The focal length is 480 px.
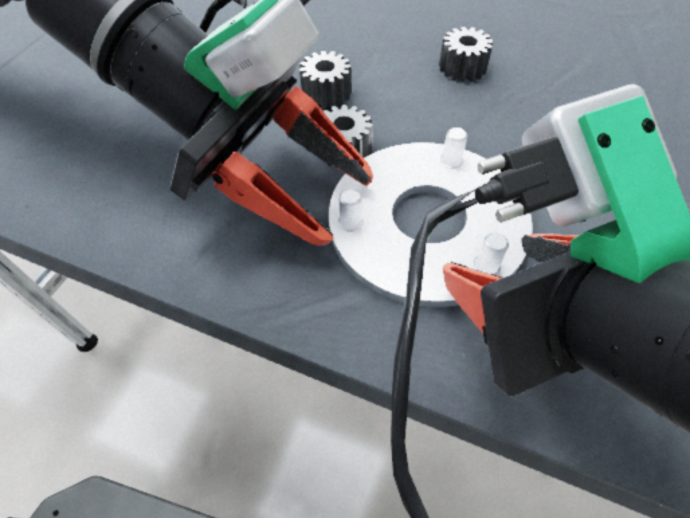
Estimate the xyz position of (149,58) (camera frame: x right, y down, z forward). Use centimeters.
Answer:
(-10.5, -10.7, 26.2)

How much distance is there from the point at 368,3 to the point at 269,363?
0.954 metres

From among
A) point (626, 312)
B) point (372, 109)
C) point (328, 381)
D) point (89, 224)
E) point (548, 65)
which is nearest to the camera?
point (626, 312)

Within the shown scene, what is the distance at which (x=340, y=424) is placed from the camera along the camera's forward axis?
1.152m

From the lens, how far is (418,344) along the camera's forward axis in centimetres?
27.9

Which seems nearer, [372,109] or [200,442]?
[372,109]

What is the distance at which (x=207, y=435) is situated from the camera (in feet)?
3.764

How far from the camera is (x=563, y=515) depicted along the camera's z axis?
102.4 cm

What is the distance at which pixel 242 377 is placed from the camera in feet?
4.028

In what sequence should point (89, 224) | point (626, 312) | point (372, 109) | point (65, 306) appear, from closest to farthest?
1. point (626, 312)
2. point (89, 224)
3. point (372, 109)
4. point (65, 306)

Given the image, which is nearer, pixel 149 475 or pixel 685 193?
pixel 685 193

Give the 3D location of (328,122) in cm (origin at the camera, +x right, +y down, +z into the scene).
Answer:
(-1.1, -8.8, 31.2)

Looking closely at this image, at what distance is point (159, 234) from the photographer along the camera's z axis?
1.082 ft

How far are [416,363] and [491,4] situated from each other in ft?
1.292

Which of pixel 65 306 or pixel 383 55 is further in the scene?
pixel 65 306

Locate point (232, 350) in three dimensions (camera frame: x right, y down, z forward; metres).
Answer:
(-0.299, 0.247, 1.271)

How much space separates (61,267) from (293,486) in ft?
2.981

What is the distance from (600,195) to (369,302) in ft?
0.514

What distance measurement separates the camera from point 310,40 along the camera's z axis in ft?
0.776

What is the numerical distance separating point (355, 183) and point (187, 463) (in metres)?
1.012

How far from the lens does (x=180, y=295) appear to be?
30.2cm

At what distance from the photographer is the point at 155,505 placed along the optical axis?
753 mm

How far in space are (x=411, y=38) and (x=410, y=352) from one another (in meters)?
0.396
